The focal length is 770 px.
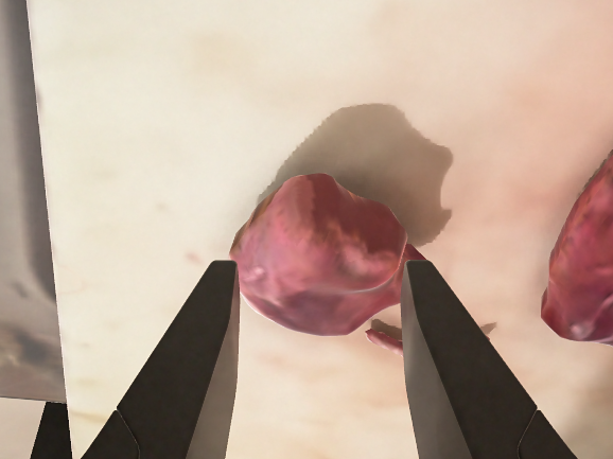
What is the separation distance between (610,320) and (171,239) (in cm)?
12.7

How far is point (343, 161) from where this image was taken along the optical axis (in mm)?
209

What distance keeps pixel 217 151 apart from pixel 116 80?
3.2 centimetres

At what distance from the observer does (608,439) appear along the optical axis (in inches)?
11.47

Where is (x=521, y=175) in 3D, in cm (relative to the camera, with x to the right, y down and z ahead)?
(6.0, -1.5, 21.4)

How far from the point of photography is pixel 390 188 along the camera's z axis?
21.5 cm

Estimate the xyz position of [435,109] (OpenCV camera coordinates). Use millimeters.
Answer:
(34, -31, 200)

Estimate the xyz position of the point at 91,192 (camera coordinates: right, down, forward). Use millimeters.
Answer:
(-59, -10, 212)

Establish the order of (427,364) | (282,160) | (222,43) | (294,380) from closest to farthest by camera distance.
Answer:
(427,364)
(222,43)
(282,160)
(294,380)

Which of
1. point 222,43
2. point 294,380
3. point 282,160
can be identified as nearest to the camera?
point 222,43

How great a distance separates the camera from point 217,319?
11.1 centimetres

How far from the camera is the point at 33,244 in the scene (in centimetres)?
23.9

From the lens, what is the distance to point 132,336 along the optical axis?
247mm

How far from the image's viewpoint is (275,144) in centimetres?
20.5

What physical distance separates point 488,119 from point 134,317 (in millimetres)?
123

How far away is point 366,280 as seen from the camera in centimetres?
19.3

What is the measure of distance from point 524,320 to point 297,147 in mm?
100

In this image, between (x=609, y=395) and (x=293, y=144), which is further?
(x=609, y=395)

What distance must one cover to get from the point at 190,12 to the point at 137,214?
63 millimetres

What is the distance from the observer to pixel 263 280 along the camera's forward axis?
19.7 centimetres

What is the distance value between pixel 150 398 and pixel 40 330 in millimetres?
181

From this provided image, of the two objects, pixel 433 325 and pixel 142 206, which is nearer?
pixel 433 325

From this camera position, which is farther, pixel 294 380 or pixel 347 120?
pixel 294 380
